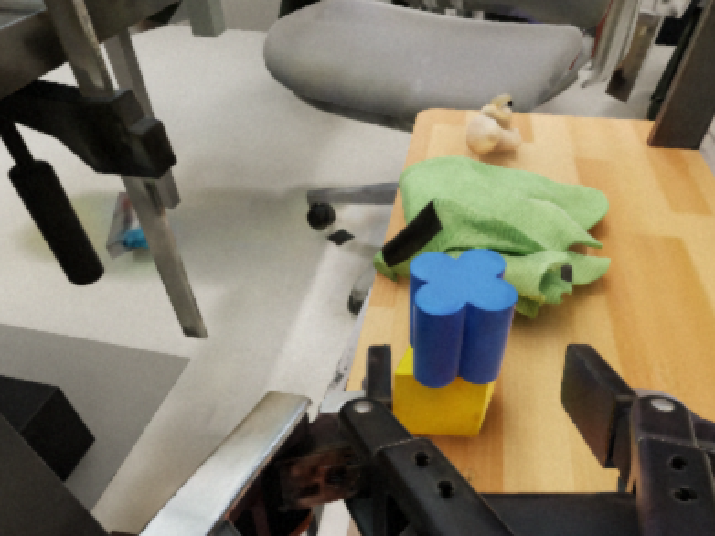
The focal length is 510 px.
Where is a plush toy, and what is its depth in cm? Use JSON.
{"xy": [490, 117], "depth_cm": 41.9}
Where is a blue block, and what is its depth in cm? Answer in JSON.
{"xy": [459, 339], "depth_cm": 18.9}
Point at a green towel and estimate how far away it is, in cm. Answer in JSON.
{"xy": [500, 207], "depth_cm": 30.1}
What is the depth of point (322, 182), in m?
1.536
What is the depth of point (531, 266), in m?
0.258
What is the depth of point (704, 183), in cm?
39.3
